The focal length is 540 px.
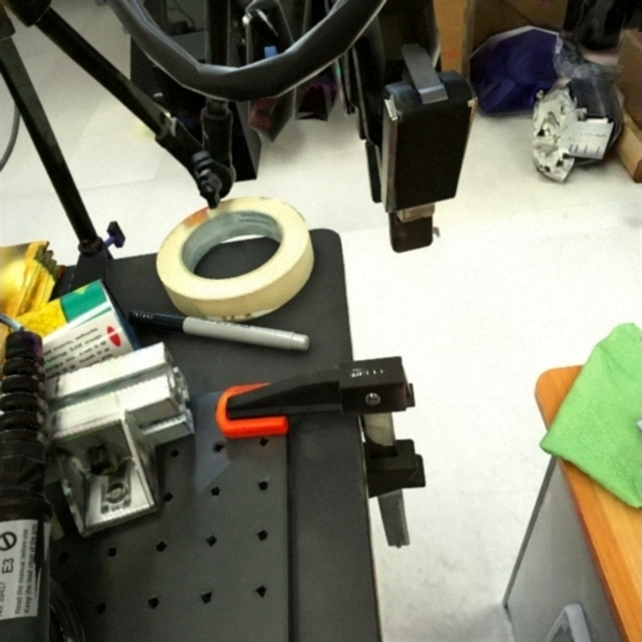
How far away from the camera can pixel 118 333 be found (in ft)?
1.037

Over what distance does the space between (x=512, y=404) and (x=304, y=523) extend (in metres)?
0.937

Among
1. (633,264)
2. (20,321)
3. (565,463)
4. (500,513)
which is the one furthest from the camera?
(633,264)

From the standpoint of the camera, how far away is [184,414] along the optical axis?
0.298 metres

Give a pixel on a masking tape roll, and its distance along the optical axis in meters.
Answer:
[200, 239], 0.423 meters

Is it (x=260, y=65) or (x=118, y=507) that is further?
(x=118, y=507)

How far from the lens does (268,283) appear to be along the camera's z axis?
362 millimetres

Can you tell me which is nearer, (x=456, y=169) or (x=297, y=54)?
(x=297, y=54)

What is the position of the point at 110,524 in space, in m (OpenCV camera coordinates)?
(-0.105, 0.102, 0.273)

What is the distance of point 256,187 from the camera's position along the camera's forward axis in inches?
70.28

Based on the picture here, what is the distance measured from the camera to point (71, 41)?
33.7 centimetres

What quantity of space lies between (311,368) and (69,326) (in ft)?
0.471

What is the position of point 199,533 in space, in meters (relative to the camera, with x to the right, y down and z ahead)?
(-0.060, 0.105, 0.269)

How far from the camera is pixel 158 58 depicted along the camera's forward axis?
95mm

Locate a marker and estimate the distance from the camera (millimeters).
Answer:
[262, 338], 350 millimeters

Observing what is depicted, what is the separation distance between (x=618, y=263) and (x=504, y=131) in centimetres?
67.0

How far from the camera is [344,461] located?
0.295 m

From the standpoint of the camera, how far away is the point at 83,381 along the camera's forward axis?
0.293 metres

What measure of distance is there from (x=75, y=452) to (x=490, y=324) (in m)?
1.118
